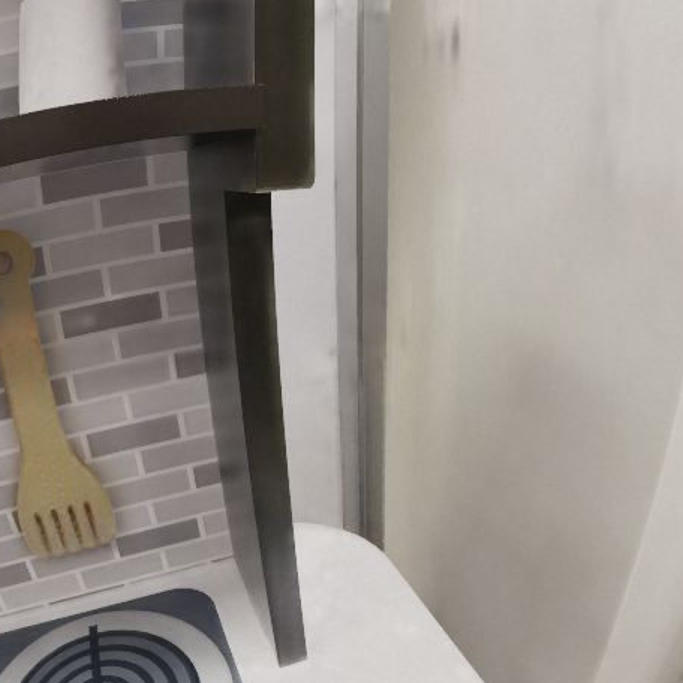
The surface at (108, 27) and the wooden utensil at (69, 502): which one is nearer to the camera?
surface at (108, 27)
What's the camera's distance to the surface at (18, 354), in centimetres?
21.9
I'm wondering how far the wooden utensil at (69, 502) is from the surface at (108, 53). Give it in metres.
0.186
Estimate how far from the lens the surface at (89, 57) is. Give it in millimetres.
151
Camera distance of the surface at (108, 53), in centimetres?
15.6
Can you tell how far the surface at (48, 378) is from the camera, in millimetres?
230
